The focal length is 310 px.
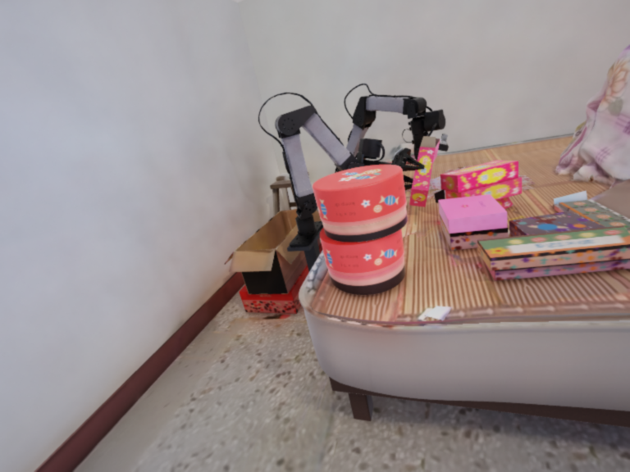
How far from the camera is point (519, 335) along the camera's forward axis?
54.4 centimetres

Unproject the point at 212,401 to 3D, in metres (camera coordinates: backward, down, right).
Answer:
(-1.056, 0.557, -0.347)

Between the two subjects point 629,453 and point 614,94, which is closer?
point 629,453

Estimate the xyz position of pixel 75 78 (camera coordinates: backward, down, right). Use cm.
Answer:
(-100.6, -50.7, -77.1)

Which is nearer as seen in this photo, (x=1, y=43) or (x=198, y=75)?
(x=1, y=43)

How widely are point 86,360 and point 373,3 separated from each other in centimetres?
209.2

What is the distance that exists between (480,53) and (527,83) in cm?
29.3

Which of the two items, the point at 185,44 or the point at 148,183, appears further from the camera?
the point at 185,44

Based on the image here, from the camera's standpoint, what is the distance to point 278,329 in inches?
52.68

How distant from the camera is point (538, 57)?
1594mm

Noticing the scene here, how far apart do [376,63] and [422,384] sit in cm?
177.2

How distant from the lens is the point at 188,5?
151.4 centimetres

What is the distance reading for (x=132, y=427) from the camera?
102.4 cm

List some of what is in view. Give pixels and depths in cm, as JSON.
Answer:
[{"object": "red round tin", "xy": [362, 196], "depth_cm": 60.7}]

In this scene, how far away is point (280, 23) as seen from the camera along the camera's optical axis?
189.4cm

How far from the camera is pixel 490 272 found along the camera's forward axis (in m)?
0.669

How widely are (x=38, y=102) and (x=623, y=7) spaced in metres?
2.366

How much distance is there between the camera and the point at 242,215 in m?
1.828
